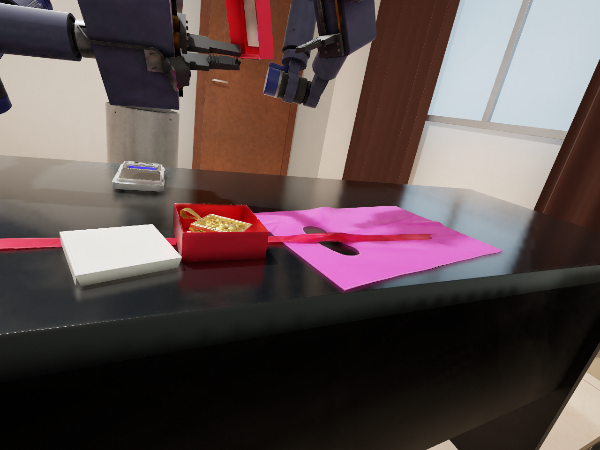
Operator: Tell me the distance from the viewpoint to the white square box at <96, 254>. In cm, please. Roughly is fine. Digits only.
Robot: 24
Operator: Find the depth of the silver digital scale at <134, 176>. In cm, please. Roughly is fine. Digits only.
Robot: 43
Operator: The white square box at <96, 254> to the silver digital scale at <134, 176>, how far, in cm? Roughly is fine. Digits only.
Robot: 22
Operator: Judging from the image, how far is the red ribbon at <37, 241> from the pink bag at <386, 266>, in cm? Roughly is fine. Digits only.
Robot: 31
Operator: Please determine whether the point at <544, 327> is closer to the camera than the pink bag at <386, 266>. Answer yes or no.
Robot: no
